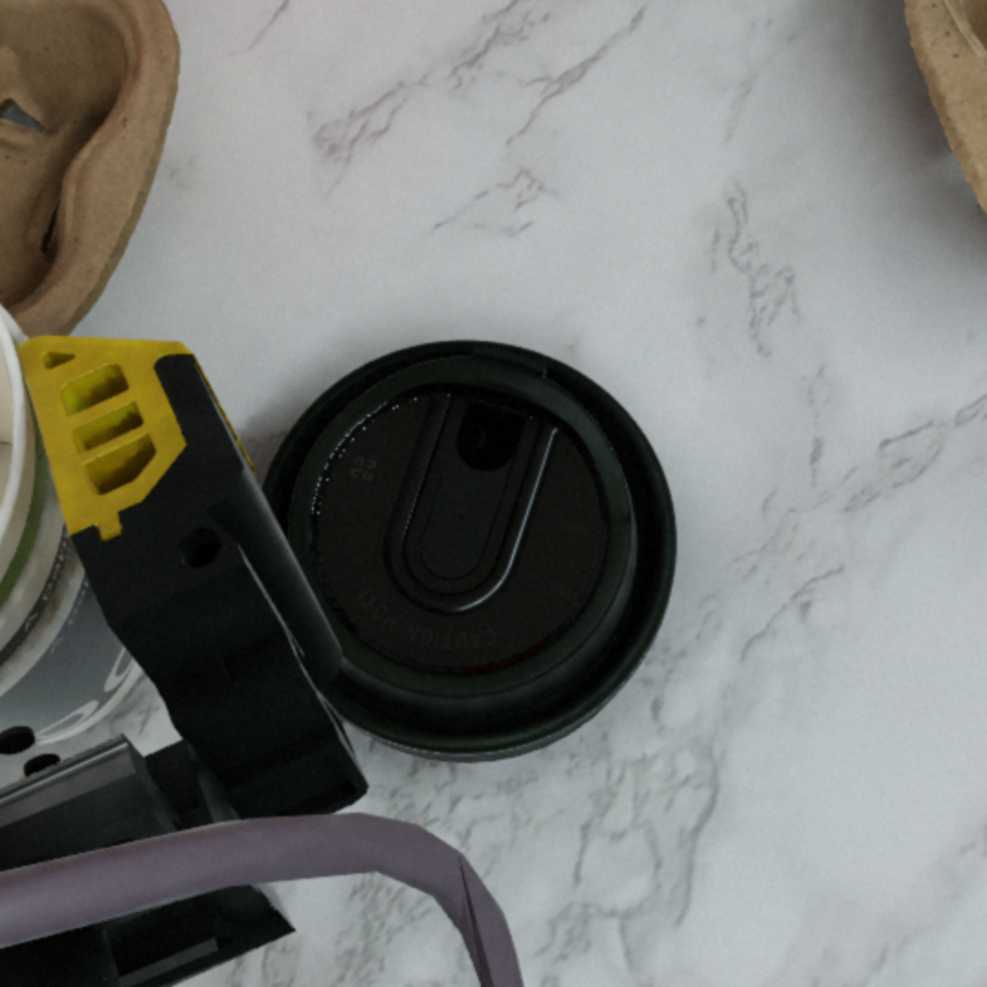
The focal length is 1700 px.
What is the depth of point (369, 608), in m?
0.350
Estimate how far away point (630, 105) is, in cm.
41.6
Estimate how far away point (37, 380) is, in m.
0.266
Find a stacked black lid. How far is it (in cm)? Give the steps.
Location: (523, 571)
Endpoints: (424, 343), (537, 744)
Apparent span = √((537 − 424)² + (744 − 343)²) = 417 px
Actual span ≈ 9.0 cm
Depth = focal length × actual span ÷ apparent span = 1700 × 9.0 ÷ 417 = 36.7 cm
